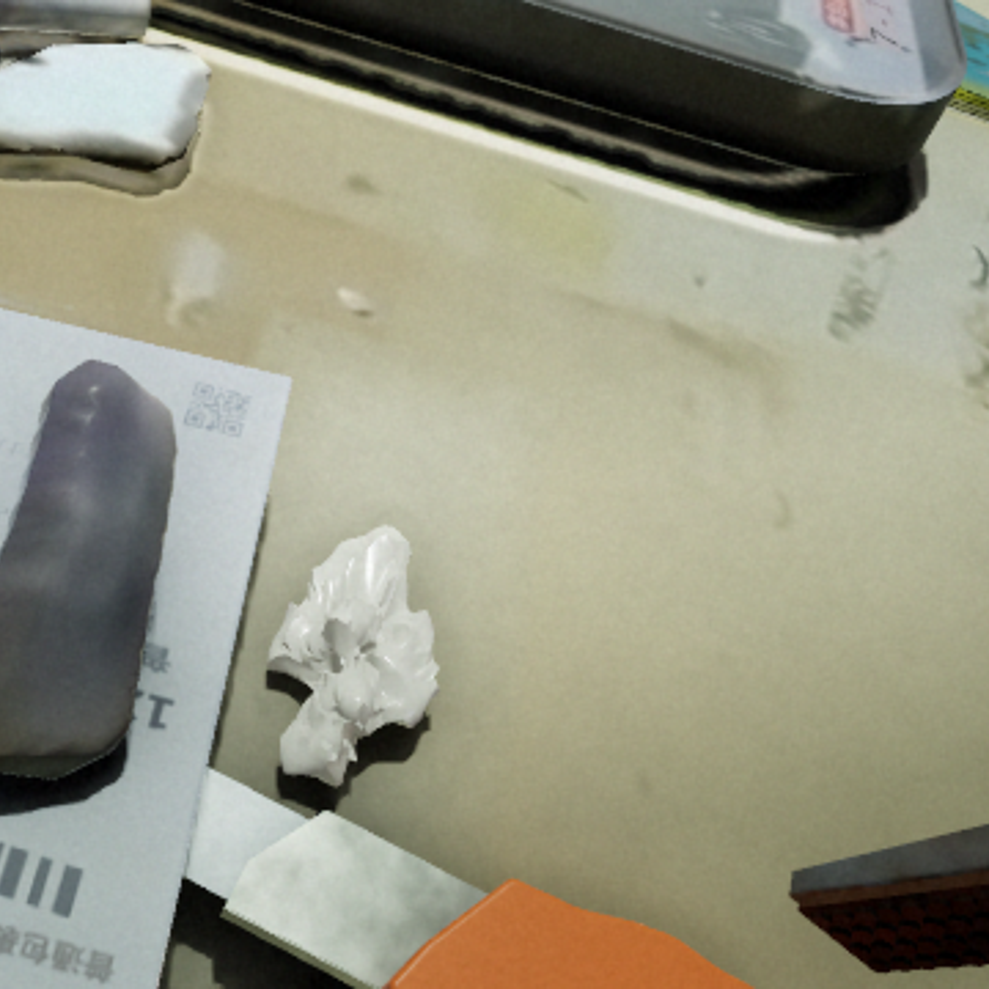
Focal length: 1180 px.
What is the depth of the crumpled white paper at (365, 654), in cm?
22.4
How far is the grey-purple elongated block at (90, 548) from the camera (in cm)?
18.3
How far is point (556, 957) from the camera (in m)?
0.183
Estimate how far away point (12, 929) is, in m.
0.162
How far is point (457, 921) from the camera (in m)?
0.182
